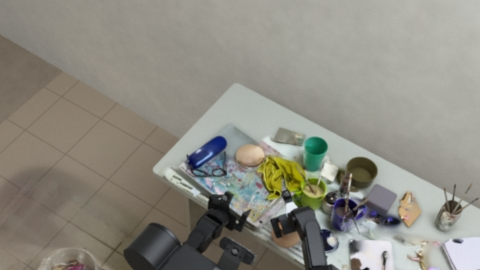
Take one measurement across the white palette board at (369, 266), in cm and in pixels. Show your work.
True size ~ 14.9 cm
Edges: (351, 268), (394, 265)
Apparent size = sqrt((394 - 351)**2 + (268 - 265)**2) = 43 px
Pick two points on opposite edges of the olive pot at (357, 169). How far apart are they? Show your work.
True size ~ 12.2 cm
Edges: (361, 156), (361, 188)
Apparent size = 188 - 156 = 32 px
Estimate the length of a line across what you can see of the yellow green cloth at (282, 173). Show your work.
True size ~ 14.3 cm
Edges: (264, 180), (301, 167)
Apparent size = sqrt((301 - 264)**2 + (180 - 167)**2) = 39 px
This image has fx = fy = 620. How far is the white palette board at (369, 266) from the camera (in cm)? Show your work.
Depth = focal length * true size / apparent size = 620 * 14.9 / 43 = 214.8 cm
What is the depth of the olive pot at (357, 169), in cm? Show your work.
Depth = focal length * true size / apparent size = 620 * 12.2 / 32 = 236.4 cm
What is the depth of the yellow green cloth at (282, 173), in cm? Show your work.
Depth = focal length * true size / apparent size = 620 * 14.3 / 39 = 227.3 cm
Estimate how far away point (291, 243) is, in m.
2.130
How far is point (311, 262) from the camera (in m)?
1.835
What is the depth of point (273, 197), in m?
2.247
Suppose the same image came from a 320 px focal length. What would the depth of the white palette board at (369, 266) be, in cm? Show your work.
Depth = focal length * true size / apparent size = 320 * 14.9 / 43 = 110.9 cm
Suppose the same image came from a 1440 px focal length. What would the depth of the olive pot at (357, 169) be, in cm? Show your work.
Depth = focal length * true size / apparent size = 1440 * 12.2 / 32 = 549.0 cm
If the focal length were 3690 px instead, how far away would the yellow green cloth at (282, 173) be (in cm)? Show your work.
Depth = focal length * true size / apparent size = 3690 * 14.3 / 39 = 1353.0 cm
